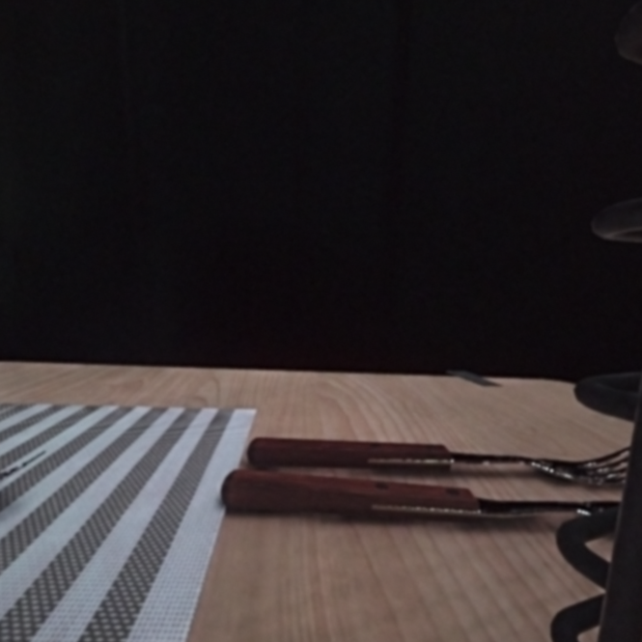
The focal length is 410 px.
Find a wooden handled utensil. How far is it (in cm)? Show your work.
Position in the image: (338, 502)
Opposite edges: (418, 520), (421, 484)
Span in pixels = sqrt((421 - 418)^2 + (520 - 484)^2) = 36 px
Actual span ≈ 1.3 cm
Distance from the camera = focal length * actual span / span in pixels = 410 * 1.3 / 36 = 14.8 cm
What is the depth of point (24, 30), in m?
1.18
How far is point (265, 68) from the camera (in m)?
1.13
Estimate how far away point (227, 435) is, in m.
0.23
